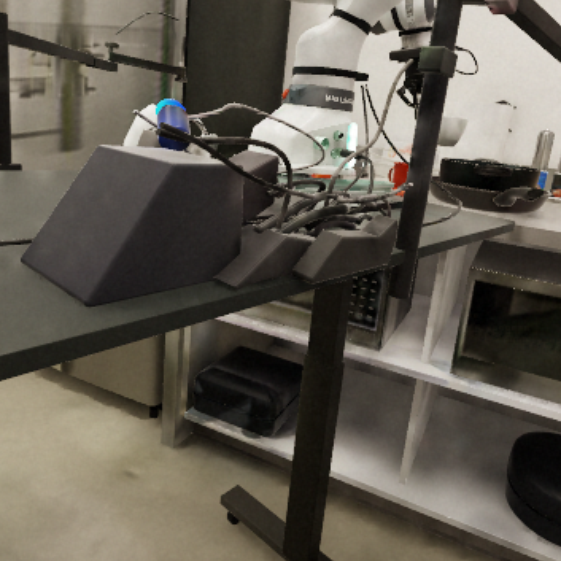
how much behind the black frying pan at (482, 202) is point (142, 469)
Measure in meters. approximately 0.4 metres
Between the sandwich press at (269, 393) and point (510, 366), which is nearer the lens? point (510, 366)
Roughly how much farther back than point (302, 394) is point (46, 390)? Measure in meters. approximately 0.8 metres
What's the distance to the microwave at (545, 305) from the camera position? Measure in meters. approximately 1.1 metres
Verify: point (499, 185) has smaller depth from the camera than point (272, 40). yes
